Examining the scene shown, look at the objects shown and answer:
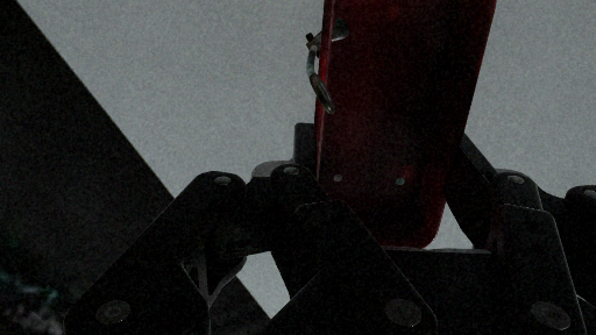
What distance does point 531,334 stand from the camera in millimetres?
73

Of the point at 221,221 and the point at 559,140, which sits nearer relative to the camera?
the point at 221,221

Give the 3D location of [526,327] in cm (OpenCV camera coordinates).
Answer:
(3.7, 2.6, 7.4)

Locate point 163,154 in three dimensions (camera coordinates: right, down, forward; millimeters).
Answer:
(-75, -7, 252)

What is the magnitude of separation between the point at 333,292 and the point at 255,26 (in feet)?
0.534

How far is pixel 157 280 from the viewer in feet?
0.279

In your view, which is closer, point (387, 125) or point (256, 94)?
point (387, 125)

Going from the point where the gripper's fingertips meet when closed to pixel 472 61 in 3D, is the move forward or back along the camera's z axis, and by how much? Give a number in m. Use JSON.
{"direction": "back", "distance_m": 0.035}

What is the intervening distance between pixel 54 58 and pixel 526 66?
1.352ft

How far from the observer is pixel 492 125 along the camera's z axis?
0.804ft

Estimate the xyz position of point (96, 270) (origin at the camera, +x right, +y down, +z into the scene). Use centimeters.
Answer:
(-25.2, 12.9, 56.8)

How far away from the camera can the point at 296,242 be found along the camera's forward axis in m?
0.107

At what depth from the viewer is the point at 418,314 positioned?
7.4 centimetres

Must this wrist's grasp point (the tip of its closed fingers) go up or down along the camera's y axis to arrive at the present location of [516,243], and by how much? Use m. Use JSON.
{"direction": "down", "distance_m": 0.024}

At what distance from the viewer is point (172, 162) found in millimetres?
255

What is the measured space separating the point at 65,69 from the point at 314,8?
329 mm

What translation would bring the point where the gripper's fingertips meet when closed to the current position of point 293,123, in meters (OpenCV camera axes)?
(-0.031, -0.015, 0.071)

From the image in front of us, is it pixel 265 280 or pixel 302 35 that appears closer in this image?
pixel 302 35

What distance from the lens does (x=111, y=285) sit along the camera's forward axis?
83mm

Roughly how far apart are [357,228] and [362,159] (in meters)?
0.082

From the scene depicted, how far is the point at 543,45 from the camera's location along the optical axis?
0.225 metres

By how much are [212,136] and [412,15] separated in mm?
134

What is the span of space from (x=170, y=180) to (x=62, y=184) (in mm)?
312

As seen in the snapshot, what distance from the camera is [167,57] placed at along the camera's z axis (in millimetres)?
226

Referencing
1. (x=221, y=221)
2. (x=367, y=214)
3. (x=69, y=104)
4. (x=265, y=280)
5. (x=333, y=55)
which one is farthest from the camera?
(x=69, y=104)

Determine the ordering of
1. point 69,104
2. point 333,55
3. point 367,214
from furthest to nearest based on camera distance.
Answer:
1. point 69,104
2. point 367,214
3. point 333,55

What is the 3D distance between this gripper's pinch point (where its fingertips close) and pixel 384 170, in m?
0.011
